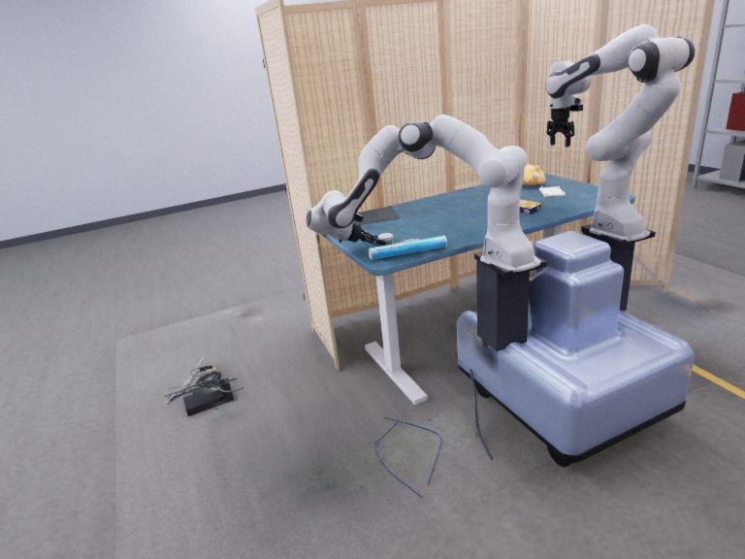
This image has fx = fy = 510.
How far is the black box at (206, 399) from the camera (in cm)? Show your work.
Actual span ~ 22.2 cm
Opposite edges: (185, 407), (231, 391)
Span in the image = sqrt((231 - 185)**2 + (407 - 391)**2) = 49 px
Distance = focal length * actual span / span in the image = 510 * 22.2 / 49 = 231.1 cm
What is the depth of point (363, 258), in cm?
202.6
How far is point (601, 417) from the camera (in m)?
1.751
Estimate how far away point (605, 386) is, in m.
1.733
